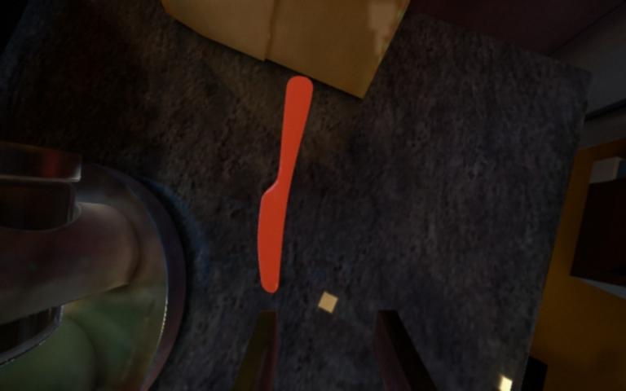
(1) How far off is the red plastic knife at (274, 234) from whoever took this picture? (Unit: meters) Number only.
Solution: 0.138
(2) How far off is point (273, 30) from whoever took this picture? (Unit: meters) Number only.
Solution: 0.129
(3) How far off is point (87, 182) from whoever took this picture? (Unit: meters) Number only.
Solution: 0.122
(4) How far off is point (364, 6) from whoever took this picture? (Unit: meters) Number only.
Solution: 0.093
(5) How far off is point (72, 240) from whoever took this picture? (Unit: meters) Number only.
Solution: 0.086
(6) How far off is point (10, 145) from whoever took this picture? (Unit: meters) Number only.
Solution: 0.069
